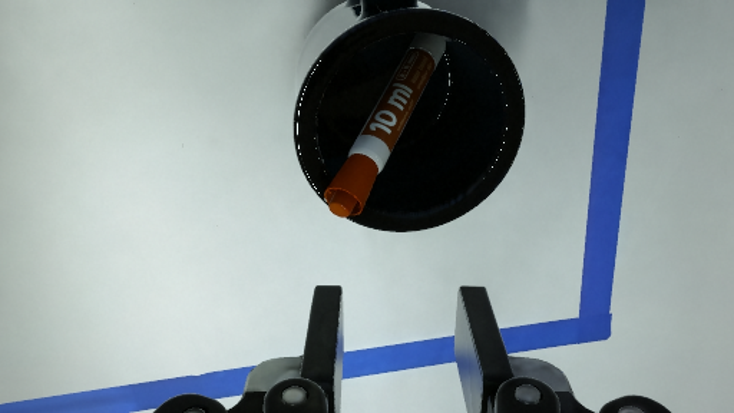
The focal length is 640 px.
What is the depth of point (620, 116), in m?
0.400
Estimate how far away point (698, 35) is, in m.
0.385
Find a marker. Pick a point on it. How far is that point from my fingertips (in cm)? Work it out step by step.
Where the fingertips would meet: at (399, 315), depth ~ 17.1 cm
Marker: at (427, 45), depth ~ 32.8 cm
Forward = object depth - fingertip depth = 32.8 - 17.1 = 15.7 cm
Right of the fingertips ~ 2.3 cm
Down from the fingertips ~ -11.2 cm
Total distance = sqrt(forward**2 + right**2 + down**2) = sqrt(15.7**2 + 2.3**2 + (-11.2)**2) = 19.4 cm
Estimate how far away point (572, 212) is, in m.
0.424
